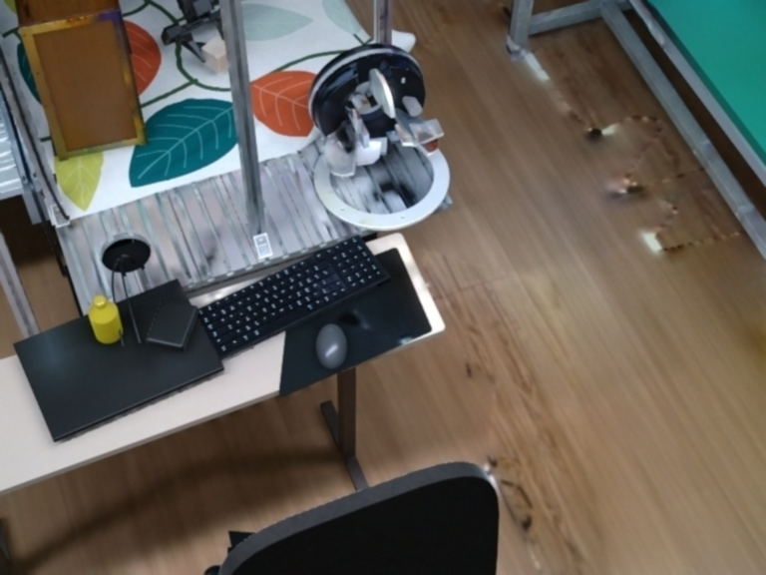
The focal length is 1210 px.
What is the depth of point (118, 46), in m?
2.375
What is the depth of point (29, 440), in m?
2.227
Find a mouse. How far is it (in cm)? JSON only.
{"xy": [332, 335], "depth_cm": 233.1}
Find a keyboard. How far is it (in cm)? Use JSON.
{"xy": [279, 294], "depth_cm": 240.4}
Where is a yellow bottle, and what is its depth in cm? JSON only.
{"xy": [108, 329], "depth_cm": 227.7}
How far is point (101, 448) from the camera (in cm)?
222.1
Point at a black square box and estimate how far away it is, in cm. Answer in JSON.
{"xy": [180, 322], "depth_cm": 232.2}
